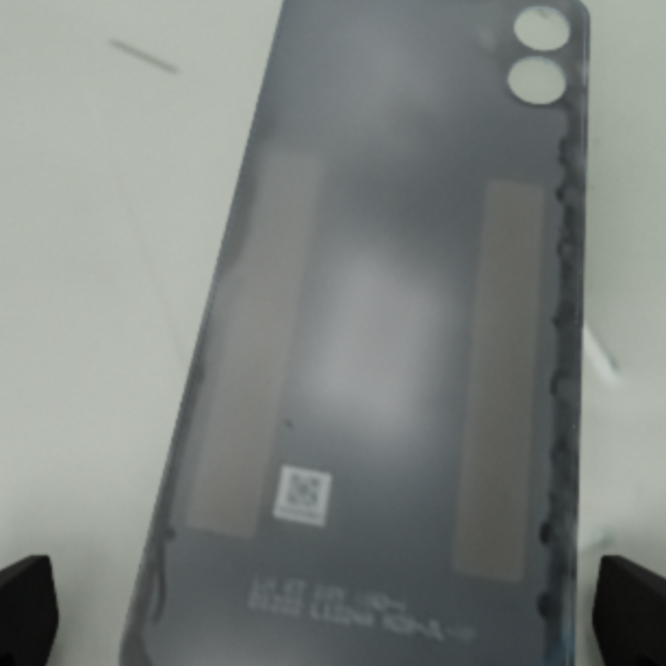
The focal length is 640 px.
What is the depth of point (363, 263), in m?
0.134
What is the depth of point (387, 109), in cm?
14.8
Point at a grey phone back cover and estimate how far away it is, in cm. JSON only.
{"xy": [385, 122], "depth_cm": 14.6}
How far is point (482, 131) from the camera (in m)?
0.145
